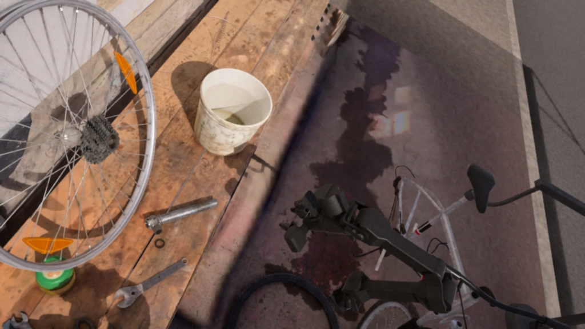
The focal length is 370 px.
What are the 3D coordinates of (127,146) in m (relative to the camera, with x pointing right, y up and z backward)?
(-0.504, 0.055, -1.125)

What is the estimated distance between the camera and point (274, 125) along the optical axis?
267.8cm

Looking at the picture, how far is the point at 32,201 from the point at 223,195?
0.578 metres

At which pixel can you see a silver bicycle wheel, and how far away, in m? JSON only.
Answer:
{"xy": [11, 14], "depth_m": 0.598}

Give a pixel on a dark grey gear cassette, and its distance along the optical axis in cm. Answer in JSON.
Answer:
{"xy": [96, 133], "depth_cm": 77.6}

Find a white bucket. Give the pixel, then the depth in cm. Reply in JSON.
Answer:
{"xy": [223, 115], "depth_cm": 115.2}

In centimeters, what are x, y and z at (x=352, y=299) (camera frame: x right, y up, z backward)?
(16.7, -37.7, -103.3)

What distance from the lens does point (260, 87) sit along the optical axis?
1204 mm

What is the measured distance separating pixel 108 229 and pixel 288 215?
1.445m

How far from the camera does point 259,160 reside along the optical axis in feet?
8.107

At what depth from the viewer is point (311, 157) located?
8.733 feet

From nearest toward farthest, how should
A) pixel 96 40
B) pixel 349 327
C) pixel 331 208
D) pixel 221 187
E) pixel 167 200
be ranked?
pixel 331 208 < pixel 96 40 < pixel 167 200 < pixel 221 187 < pixel 349 327

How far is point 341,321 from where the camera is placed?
213.6cm

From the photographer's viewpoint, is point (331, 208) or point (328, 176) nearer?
point (331, 208)

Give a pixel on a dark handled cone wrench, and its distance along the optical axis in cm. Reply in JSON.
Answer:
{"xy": [127, 292], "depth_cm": 93.1}

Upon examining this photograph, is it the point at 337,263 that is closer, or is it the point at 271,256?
the point at 271,256

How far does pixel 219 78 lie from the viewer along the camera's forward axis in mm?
1187

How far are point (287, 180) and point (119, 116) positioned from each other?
143.4 centimetres

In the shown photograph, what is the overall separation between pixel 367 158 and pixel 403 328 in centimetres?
148.0

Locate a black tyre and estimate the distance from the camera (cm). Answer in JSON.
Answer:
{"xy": [256, 285], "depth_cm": 200.2}

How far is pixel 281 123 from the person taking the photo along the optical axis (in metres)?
2.712

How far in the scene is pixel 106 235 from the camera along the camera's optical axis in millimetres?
939
